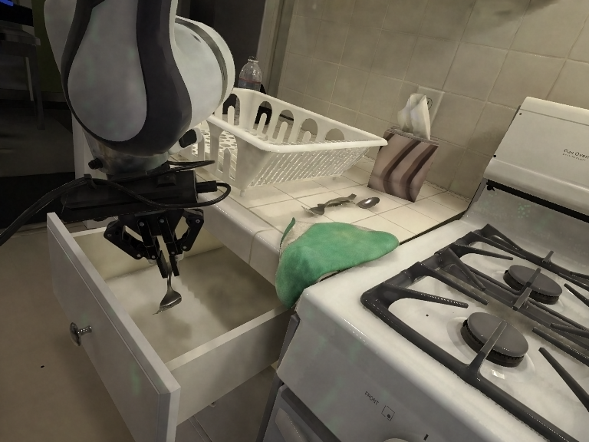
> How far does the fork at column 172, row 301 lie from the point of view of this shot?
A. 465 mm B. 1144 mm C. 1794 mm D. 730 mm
A
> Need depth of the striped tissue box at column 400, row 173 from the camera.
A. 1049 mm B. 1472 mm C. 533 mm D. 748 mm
D
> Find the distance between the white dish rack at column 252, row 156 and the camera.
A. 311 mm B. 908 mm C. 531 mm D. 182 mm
C
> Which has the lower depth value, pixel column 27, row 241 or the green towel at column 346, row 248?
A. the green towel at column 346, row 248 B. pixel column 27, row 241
A
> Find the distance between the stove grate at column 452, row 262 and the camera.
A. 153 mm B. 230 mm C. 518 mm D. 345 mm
C
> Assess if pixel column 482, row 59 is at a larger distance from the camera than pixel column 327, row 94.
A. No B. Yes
A
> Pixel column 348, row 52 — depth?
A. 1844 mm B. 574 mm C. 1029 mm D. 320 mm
C
